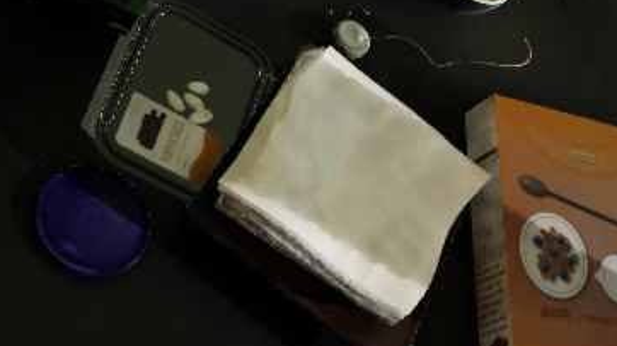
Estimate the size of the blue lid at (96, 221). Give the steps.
True size: about 9.0 cm
Edge pixels: (32, 221), (149, 221)
Size in pixels = 149 - 32 = 117 px
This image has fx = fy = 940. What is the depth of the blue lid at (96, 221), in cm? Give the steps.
Depth = focal length * true size / size in pixels = 940 * 9.0 / 117 = 72.3 cm
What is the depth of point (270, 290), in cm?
78.6
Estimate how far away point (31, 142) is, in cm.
71.8
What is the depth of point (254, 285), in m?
0.78
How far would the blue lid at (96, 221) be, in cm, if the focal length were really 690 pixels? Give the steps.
Depth = focal length * true size / size in pixels = 690 * 9.0 / 117 = 53.1 cm
